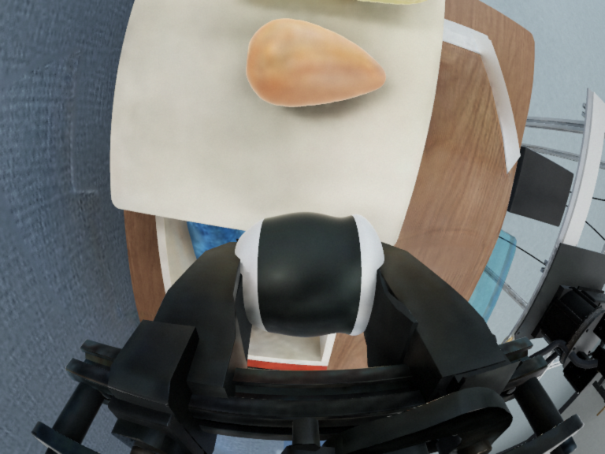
As seen in the photo, which lies farther from the camera: the orange carrot near (288,59) or the point at (100,68)?
Answer:
The point at (100,68)
In terms of depth, which comes first from the camera: the point at (246,330) or the point at (263,109)?
Answer:
The point at (246,330)
Check: the point at (186,60) nearer than 6.5 in to camera?
Answer:
Yes
What's the camera-distance offset of the point at (130,184) beyond the point at (441,448)? [inches]
Answer:
3.3 in
Looking at this photo, what's the depth of the point at (96,307)? [inches]
Answer:
7.5 in
If you stretched a string from the point at (96,307) straight to the orange carrot near (288,59), how long would it be? [inches]
Answer:
10.3 in
how far apart the point at (100,68) and the point at (246,330)
[inches]
Answer:
9.1 in
